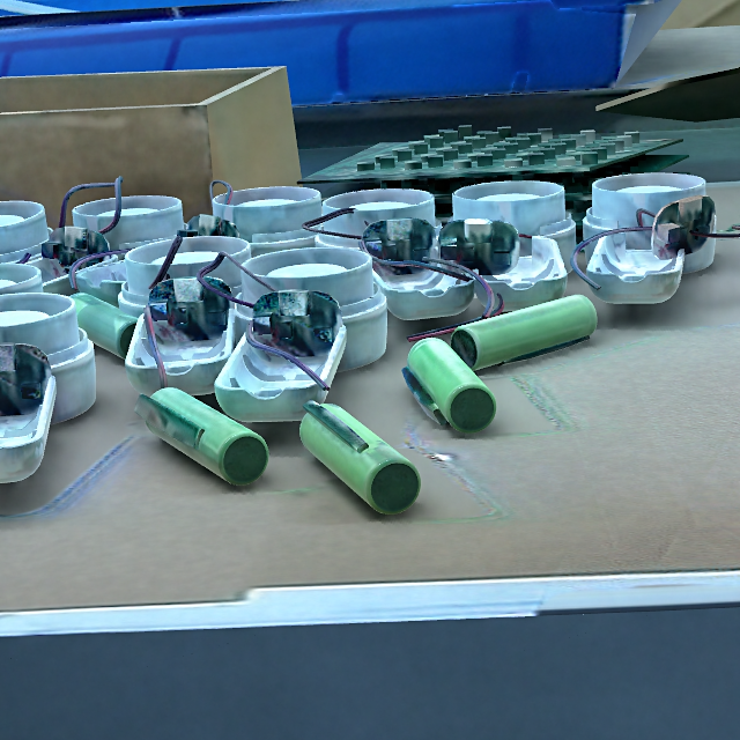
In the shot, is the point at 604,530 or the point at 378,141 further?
the point at 378,141

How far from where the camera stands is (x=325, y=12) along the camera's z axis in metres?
1.157

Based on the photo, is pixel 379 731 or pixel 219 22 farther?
pixel 219 22

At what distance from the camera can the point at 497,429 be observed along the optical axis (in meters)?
0.442

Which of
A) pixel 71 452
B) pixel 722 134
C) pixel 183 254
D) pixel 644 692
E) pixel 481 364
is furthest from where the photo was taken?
pixel 722 134

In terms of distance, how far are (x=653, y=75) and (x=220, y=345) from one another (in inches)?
30.39

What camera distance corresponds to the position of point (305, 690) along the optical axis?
33.8 cm

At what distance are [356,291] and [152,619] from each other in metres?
0.180

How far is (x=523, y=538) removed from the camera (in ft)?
1.214

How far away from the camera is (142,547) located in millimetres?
378

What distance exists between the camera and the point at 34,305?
0.494 meters

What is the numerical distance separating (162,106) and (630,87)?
572 mm

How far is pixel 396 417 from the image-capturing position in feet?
1.499

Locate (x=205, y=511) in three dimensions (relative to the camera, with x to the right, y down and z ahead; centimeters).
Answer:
(-3.9, 3.4, 39.7)

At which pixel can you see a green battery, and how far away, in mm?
(360, 461), 389 mm

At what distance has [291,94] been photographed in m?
1.158

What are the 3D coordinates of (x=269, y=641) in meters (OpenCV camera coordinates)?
(-0.020, 0.055, 0.335)
